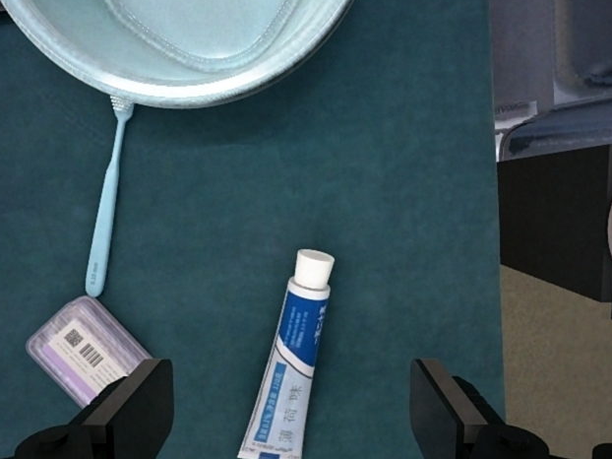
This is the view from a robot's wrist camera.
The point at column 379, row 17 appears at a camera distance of 0.357 m.
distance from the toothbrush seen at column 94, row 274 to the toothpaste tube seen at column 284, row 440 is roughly 0.223 m
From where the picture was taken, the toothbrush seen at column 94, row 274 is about 0.371 m away.
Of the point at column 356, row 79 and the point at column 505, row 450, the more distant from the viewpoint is the point at column 356, row 79.
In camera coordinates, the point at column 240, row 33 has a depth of 0.355 m.
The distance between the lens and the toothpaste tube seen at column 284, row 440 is 0.376 m.
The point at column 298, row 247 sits 0.375 m from the camera.
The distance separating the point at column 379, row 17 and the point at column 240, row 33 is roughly 0.117 m.
